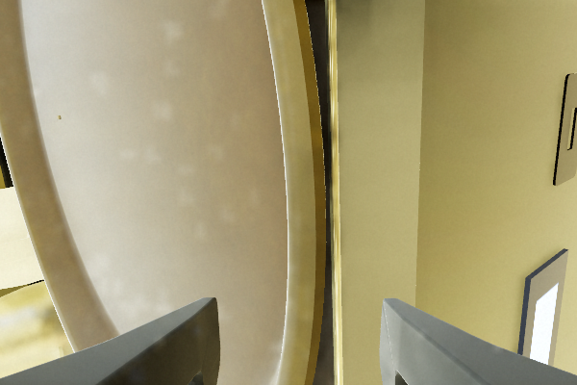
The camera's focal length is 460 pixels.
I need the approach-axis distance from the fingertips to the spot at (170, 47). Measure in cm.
9.0 centimetres
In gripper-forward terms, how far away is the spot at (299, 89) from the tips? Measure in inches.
0.3 inches
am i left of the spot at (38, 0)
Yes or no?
No
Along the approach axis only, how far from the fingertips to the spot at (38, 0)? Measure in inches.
8.3 inches
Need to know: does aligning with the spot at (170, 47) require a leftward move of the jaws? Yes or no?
Yes
